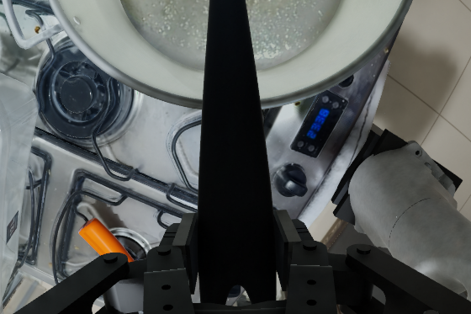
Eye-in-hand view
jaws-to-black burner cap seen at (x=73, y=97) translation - 20 cm left, then 6 cm up, then 26 cm forward
